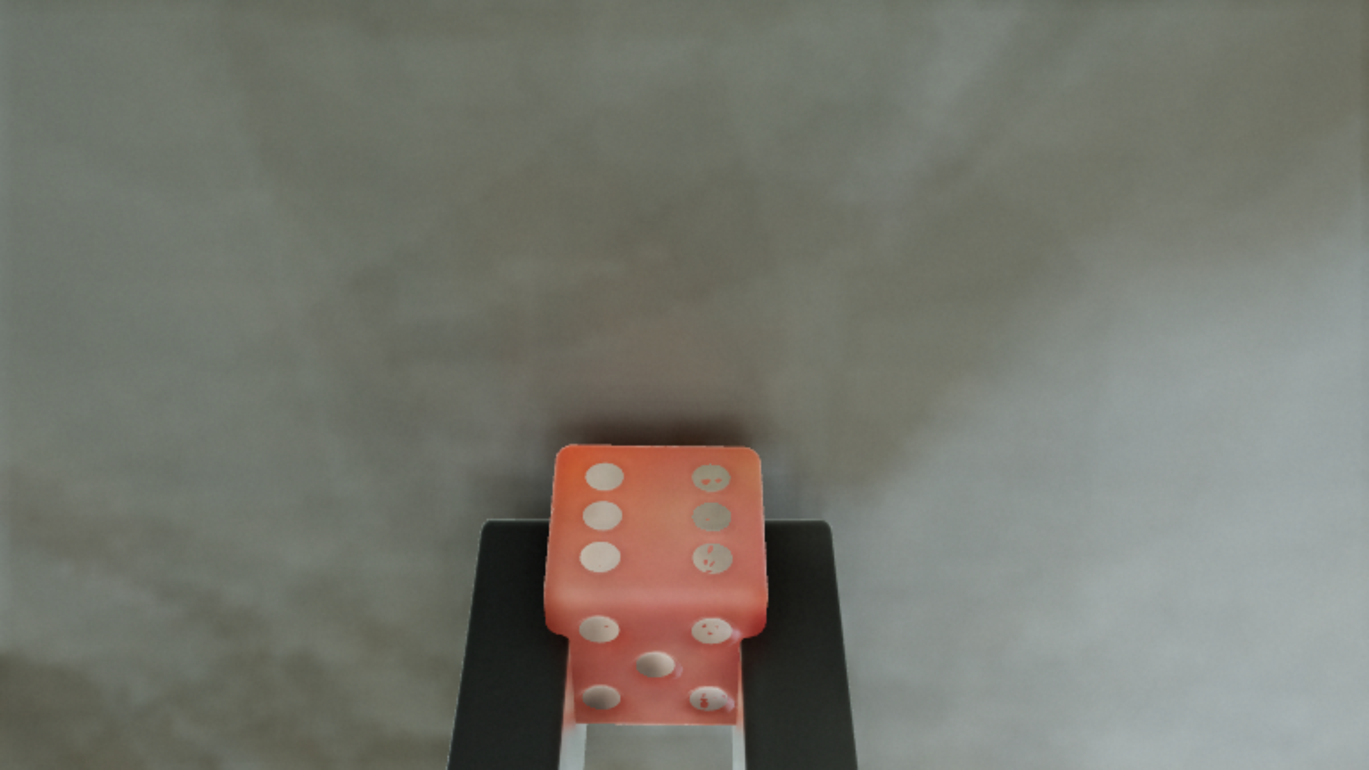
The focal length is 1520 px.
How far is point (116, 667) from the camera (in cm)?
15.2
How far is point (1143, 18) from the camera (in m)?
0.09
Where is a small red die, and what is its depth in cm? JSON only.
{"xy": [671, 646], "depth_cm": 10.4}
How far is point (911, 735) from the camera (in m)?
0.16
